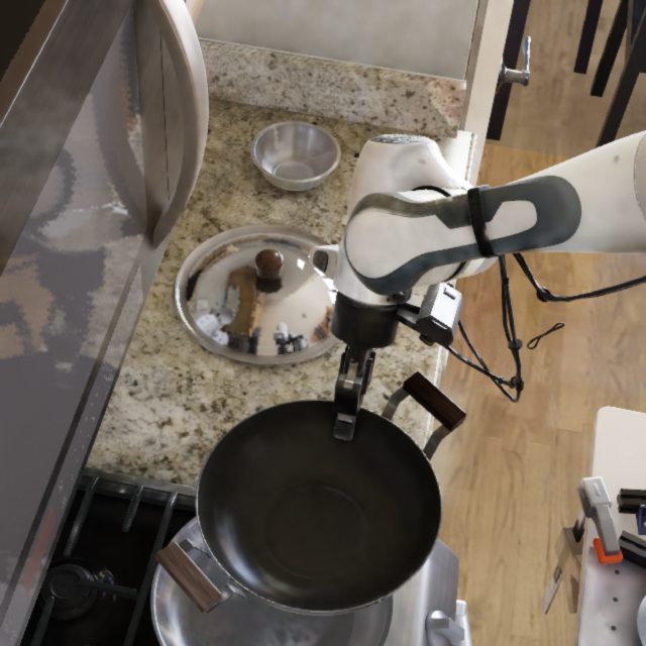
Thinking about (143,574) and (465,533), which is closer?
(143,574)

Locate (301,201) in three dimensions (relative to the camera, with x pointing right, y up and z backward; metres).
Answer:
(-0.033, 0.186, -1.926)

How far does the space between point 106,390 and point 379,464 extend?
54.1 centimetres

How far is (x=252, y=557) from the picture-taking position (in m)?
1.381

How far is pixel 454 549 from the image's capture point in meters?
2.606

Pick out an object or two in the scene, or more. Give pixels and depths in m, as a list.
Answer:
- pan [286, 469]: 1.455 m
- grate [148, 495]: 1.548 m
- small round container [292, 148]: 1.983 m
- silver handle [511, 77]: 2.143 m
- stove knob [452, 634]: 1.460 m

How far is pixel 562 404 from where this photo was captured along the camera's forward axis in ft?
9.402

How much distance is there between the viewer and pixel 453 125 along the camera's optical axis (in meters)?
2.018

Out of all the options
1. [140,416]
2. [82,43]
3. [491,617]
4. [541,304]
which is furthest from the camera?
[541,304]

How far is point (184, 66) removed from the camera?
2.952 feet

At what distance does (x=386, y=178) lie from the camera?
51.38 inches

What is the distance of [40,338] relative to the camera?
779mm

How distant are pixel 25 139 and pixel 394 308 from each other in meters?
0.737

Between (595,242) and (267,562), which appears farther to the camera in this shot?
(267,562)

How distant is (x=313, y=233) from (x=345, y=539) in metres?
0.611

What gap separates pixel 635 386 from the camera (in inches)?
114.64

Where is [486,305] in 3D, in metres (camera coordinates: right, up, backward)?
(0.394, 0.043, -3.047)

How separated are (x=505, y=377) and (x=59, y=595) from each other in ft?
5.323
